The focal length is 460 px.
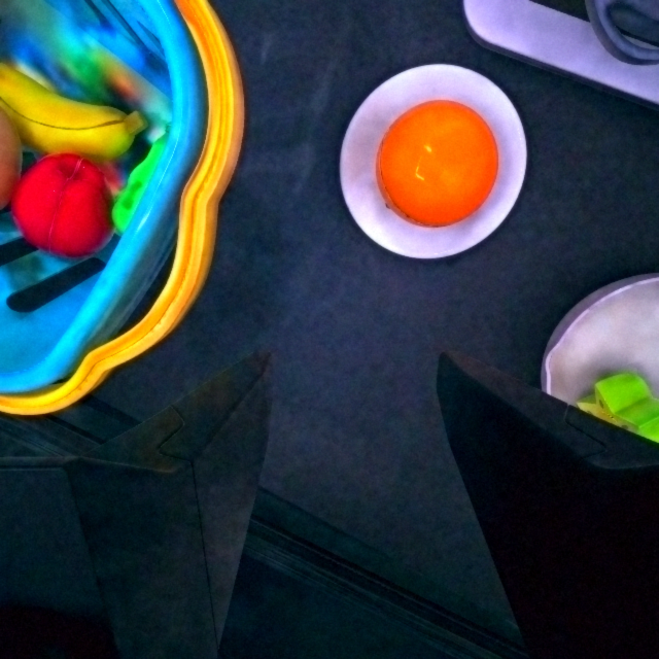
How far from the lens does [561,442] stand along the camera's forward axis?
6.3 centimetres

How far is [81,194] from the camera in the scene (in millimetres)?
243

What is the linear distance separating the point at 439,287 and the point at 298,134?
4.88 inches

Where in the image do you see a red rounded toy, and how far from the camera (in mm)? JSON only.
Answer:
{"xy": [77, 222], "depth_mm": 250}

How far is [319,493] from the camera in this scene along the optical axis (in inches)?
13.42

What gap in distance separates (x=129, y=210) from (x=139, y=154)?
0.047m

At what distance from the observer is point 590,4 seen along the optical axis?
0.553 ft

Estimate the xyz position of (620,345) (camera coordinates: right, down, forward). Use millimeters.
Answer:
(175, 10, 278)

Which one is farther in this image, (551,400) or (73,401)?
(73,401)

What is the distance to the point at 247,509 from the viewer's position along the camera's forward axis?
8.5 centimetres

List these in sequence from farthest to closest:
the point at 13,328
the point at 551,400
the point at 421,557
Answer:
1. the point at 421,557
2. the point at 13,328
3. the point at 551,400

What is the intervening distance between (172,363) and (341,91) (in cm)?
20.7

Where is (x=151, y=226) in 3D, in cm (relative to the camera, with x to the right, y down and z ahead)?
(-6.3, -3.7, 16.4)

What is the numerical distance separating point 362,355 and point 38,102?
0.235 meters

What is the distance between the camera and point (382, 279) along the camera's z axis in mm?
287

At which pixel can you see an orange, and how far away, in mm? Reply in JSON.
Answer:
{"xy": [419, 152], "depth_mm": 210}

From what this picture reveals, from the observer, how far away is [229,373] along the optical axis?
0.090 meters

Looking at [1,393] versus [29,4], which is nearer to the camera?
[1,393]

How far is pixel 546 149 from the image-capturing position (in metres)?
0.254
